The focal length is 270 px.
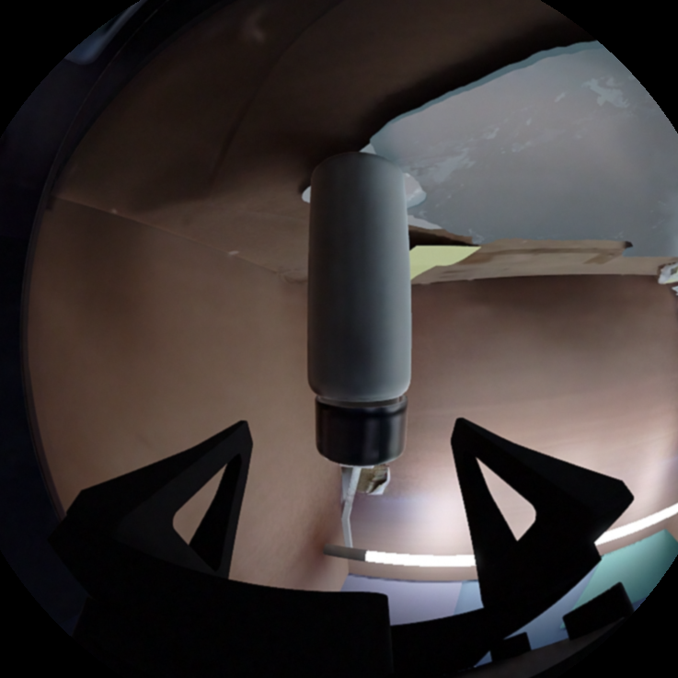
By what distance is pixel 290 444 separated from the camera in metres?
0.435

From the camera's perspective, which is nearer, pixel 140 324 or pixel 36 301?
pixel 36 301

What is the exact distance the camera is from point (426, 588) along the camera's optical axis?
1.947ft

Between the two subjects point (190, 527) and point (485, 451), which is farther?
point (190, 527)

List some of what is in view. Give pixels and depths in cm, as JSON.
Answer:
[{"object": "bottle", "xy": [370, 308], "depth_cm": 13.9}]

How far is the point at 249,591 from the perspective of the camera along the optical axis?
0.027 m

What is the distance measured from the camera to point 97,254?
0.154m

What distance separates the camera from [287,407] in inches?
17.30

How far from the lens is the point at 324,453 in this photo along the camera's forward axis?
154 mm

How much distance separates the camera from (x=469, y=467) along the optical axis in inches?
3.61

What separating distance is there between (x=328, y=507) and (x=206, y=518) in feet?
1.923

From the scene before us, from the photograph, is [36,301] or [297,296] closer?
[36,301]

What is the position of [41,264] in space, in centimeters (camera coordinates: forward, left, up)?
(10.7, 21.2, 5.5)

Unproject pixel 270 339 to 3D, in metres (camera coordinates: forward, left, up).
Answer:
(0.409, 0.104, 0.000)

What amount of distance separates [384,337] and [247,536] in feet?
1.130

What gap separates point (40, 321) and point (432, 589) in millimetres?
1079

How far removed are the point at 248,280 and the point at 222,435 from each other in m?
0.310

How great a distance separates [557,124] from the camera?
0.083 meters
